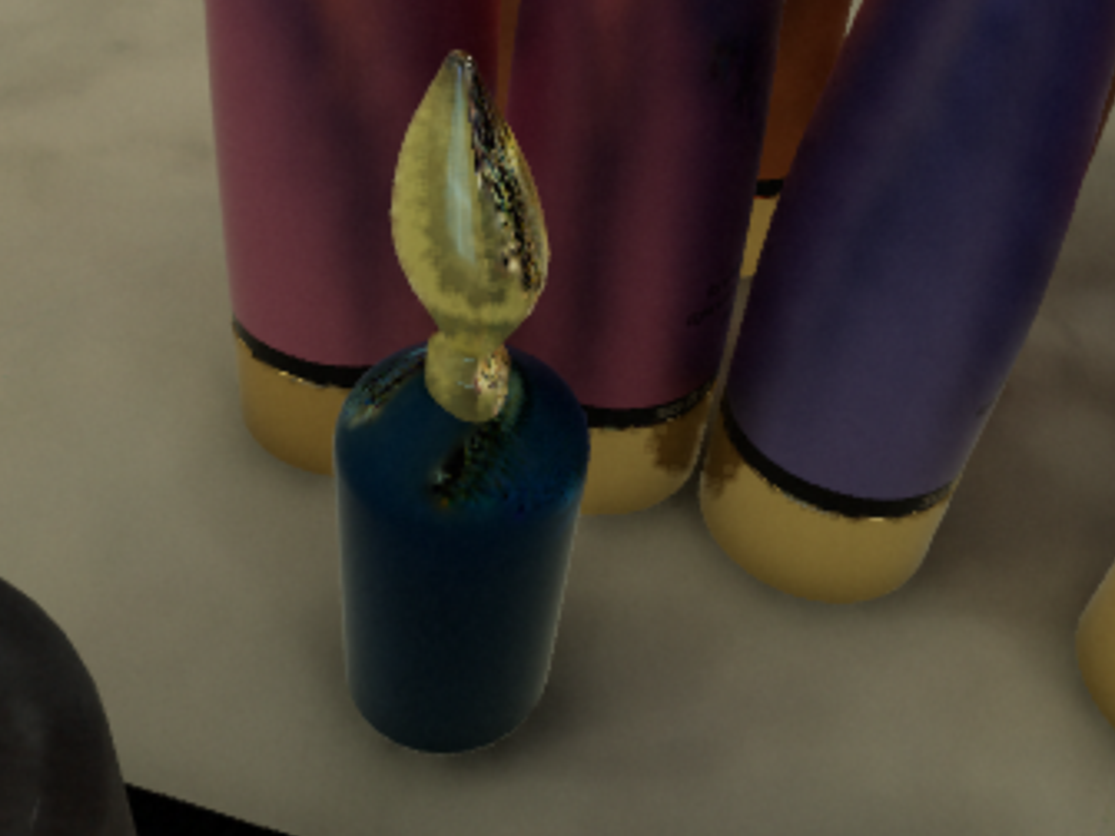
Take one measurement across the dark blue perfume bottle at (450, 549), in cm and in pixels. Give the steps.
Actual size ≈ 3.3 cm
Opposite edges: (338, 549), (574, 549)
Size in the image = 574 − 338 = 236 px
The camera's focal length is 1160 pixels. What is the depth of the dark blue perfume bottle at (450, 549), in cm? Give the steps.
Distance from the camera = focal length × actual size / size in the image = 1160 × 3.3 / 236 = 16.2 cm
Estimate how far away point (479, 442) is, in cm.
15.0
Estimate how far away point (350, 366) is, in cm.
21.0
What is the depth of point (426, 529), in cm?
14.9
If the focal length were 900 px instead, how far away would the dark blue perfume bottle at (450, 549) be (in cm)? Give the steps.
Distance from the camera = focal length × actual size / size in the image = 900 × 3.3 / 236 = 12.6 cm
